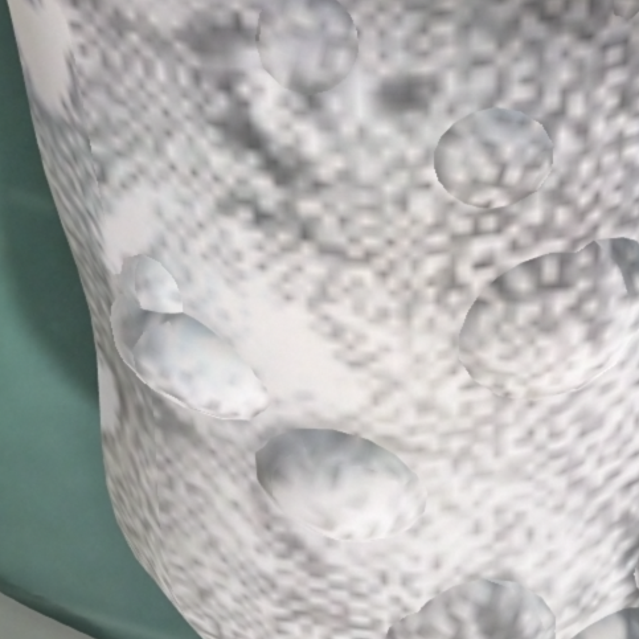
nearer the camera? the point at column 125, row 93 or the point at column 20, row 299 The point at column 125, row 93, I think.
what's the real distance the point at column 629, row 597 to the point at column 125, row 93 Estimated: 44 millimetres.
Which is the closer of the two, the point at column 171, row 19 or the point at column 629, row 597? Should be the point at column 171, row 19.
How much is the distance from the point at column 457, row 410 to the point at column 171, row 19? roughly 26 millimetres
